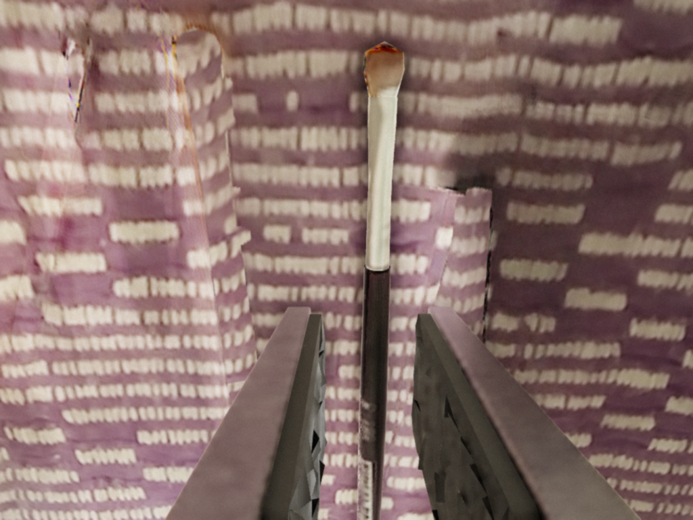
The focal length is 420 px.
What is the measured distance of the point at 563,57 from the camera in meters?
0.070

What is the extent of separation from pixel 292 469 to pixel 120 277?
6.2 cm

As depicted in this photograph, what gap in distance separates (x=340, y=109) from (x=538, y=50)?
34 millimetres

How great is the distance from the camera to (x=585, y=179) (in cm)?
7.7

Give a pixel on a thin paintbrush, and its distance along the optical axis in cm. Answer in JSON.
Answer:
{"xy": [382, 107], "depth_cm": 6.7}

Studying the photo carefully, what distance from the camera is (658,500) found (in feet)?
0.339

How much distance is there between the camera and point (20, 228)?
0.078 metres

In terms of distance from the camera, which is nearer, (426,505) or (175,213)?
(175,213)

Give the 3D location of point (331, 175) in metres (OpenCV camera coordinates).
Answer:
(-0.003, -0.015, 0.076)

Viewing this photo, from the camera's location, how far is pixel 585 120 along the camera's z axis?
2.89 inches

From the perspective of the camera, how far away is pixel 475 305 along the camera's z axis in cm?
8.5

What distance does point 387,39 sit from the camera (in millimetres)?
68

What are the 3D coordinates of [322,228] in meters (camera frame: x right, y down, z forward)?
(-0.005, -0.006, 0.079)

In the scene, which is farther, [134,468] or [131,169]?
[134,468]

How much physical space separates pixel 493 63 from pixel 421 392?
0.181 ft

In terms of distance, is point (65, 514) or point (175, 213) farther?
point (65, 514)

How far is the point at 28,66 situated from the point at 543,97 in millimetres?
86

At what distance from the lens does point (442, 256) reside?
0.081 meters
